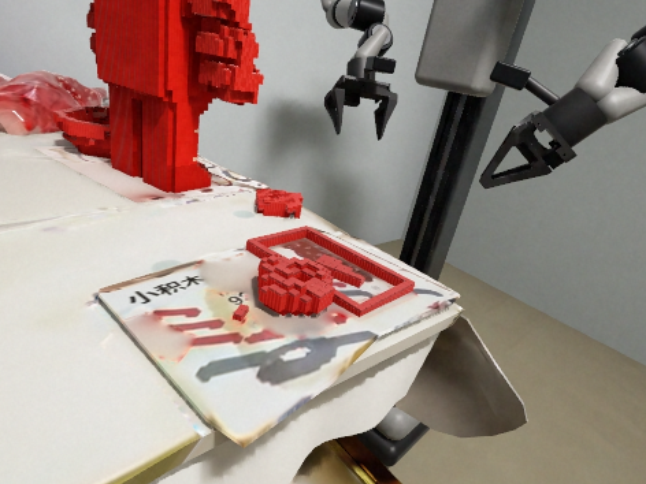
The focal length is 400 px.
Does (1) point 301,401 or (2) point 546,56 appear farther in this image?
(2) point 546,56

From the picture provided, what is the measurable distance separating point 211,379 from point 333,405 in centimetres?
15.6

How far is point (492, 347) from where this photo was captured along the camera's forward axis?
1.61 metres

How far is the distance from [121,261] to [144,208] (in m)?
0.13

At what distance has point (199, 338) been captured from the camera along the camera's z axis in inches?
10.72

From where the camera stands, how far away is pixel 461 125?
99.6 centimetres

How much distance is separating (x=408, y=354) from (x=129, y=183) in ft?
1.35

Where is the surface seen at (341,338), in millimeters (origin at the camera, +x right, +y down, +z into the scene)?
(14, 72, 294)

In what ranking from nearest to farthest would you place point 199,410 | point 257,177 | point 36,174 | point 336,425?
1. point 199,410
2. point 336,425
3. point 36,174
4. point 257,177

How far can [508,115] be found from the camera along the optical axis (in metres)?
1.95

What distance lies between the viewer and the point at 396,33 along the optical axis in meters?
1.74

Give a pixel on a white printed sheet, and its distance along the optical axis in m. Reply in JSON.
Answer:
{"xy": [192, 301], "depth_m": 0.309}

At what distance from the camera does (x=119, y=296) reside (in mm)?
296

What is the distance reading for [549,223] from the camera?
6.202 ft

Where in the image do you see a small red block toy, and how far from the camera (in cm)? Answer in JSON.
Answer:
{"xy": [337, 271], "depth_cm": 37.9}

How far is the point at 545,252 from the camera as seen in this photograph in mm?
1923

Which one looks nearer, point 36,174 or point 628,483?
point 36,174

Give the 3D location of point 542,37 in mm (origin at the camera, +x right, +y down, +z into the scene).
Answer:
(985, -917, 1796)

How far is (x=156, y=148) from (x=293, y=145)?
1.15 m
